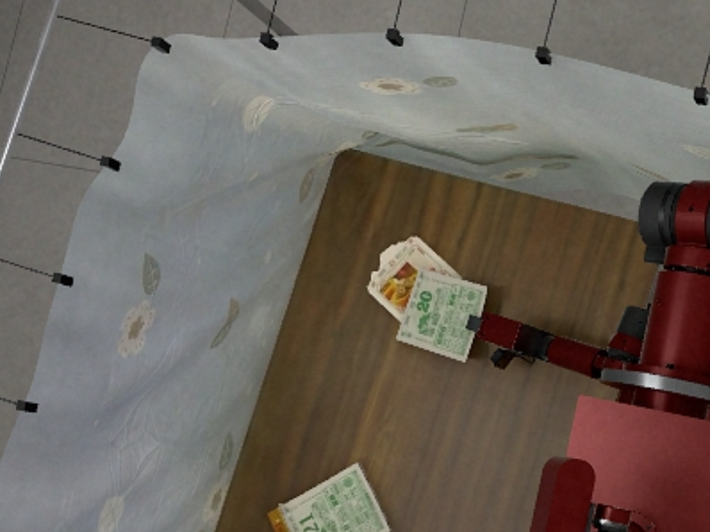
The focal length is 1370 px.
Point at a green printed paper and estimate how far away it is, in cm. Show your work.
Location: (429, 300)
Edges: (430, 351), (454, 278)
Apparent size = √((454 − 430)² + (351 − 278)²) = 77 px
Real size ≈ 12.6 cm
Distance from the camera = focal length × real size ÷ apparent size = 1370 × 12.6 ÷ 77 = 224.2 cm
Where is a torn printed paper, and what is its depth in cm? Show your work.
Location: (391, 290)
Edges: (383, 305), (435, 253)
Apparent size = √((435 − 383)² + (305 − 253)²) = 74 px
Real size ≈ 12.4 cm
Distance from the camera = focal length × real size ÷ apparent size = 1370 × 12.4 ÷ 74 = 229.6 cm
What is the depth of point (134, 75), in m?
3.414
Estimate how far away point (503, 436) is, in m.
2.224
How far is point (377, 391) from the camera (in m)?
2.301
